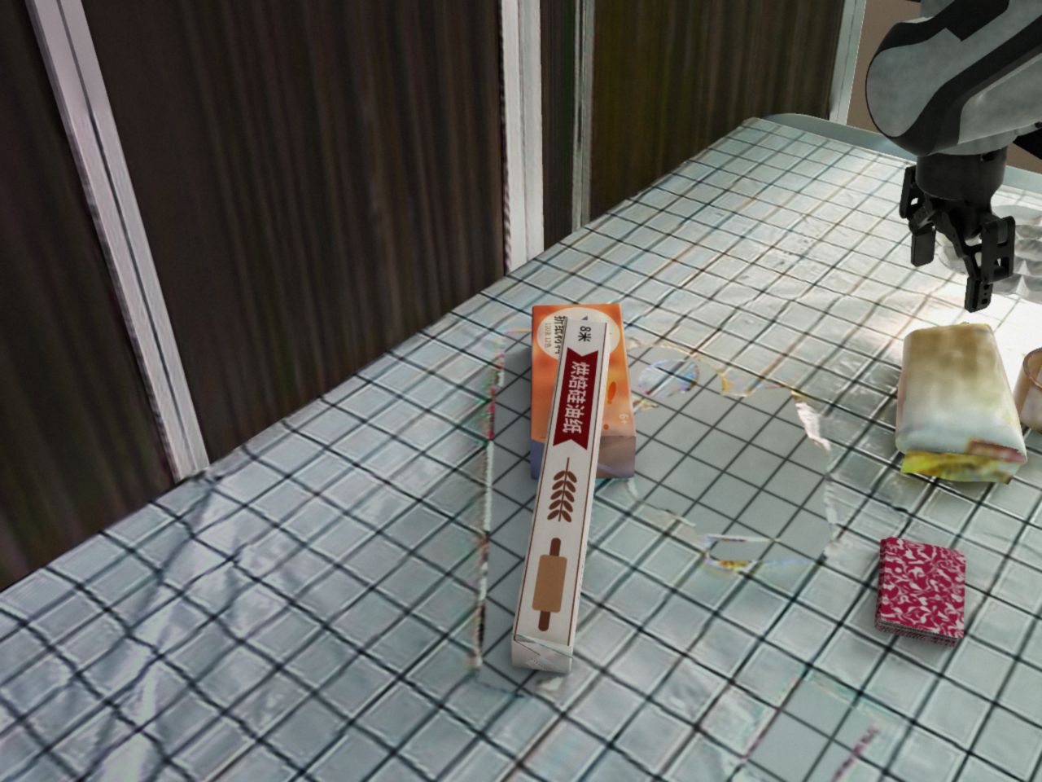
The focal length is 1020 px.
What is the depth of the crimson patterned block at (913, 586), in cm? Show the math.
True size ≈ 6.1 cm
Edge pixels: (881, 584), (964, 590)
Size in pixels = sqrt((964 - 881)^2 + (590 - 584)^2) = 83 px
Distance = focal length * true size / size in pixels = 1020 * 6.1 / 83 = 75.0 cm
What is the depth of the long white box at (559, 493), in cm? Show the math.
True size ≈ 4.5 cm
Edge pixels: (537, 491), (592, 498)
Size in pixels = sqrt((592 - 537)^2 + (498 - 491)^2) = 55 px
Distance = focal length * true size / size in pixels = 1020 * 4.5 / 55 = 83.5 cm
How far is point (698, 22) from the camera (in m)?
1.69
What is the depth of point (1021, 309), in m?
1.10
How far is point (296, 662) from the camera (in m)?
0.76
